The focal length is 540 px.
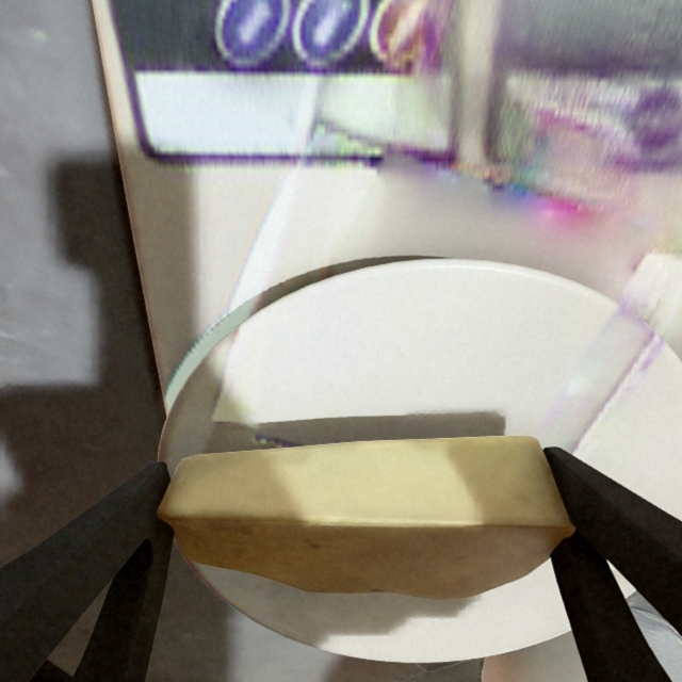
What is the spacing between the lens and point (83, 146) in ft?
0.441

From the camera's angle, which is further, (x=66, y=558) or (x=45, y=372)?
(x=45, y=372)

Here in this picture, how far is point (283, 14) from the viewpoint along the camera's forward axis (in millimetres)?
103

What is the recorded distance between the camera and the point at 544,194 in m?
0.118

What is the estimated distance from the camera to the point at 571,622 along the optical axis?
97 millimetres

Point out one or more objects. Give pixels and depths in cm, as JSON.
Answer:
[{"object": "yellow block", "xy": [310, 530], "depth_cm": 10.1}]

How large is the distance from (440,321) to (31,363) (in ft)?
0.427

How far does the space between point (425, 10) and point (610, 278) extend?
0.239ft

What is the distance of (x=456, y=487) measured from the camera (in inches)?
3.95

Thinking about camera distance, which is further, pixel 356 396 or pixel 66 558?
pixel 356 396

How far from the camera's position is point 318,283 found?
110 millimetres

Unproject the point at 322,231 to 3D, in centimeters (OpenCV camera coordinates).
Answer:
(-0.4, -2.5, 12.4)

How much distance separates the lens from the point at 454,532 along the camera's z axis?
0.322ft

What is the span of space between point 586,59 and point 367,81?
0.043 metres

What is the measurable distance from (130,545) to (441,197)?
0.092 m

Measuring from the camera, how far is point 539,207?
120 millimetres

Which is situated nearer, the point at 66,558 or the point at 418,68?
the point at 66,558

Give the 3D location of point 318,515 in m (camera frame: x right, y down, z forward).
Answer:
(-0.004, 0.032, 0.097)
